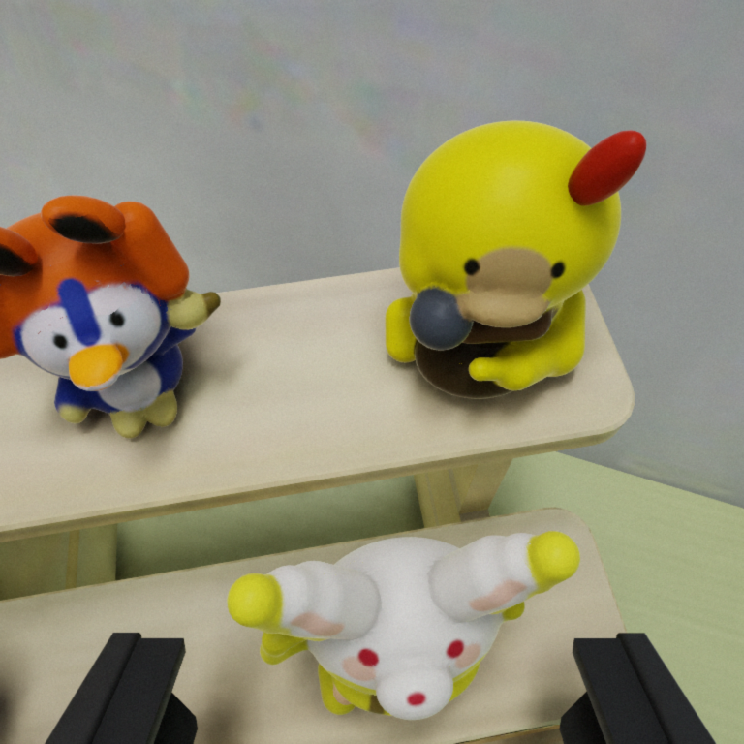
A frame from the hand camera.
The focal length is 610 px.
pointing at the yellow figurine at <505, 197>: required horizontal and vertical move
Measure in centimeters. That's 2.0 cm right and 8.0 cm up.
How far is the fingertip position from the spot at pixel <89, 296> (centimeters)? 8.1 cm, roughly.
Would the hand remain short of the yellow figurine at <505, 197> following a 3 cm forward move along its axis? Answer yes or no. no
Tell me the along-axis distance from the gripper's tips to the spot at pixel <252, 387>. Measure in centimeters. Approx. 3.8 cm.
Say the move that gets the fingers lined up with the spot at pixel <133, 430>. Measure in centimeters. Shift it 5.1 cm left and 3.1 cm up.
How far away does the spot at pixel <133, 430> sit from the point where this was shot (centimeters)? It's roughly 12.7 cm from the lens.
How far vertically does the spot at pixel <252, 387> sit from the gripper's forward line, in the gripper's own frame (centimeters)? Looks like 3.6 cm up.
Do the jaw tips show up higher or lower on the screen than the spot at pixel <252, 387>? In the image, the jaw tips appear lower than the spot at pixel <252, 387>.
